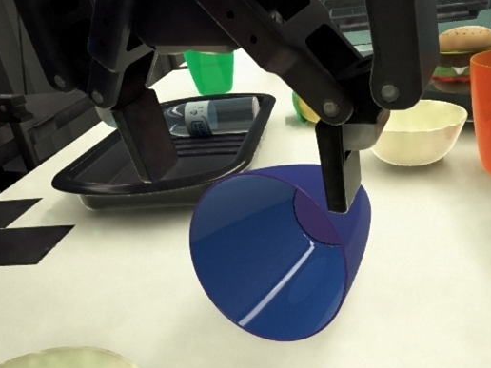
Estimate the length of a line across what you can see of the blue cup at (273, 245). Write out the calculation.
Actual size ≈ 8.3 cm
Opposite edges: (236, 325), (312, 163)
Apparent size = √((312 − 236)² + (325 − 163)²) = 179 px
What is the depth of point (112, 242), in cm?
30.2
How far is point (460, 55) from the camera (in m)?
0.481
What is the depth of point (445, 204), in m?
0.298
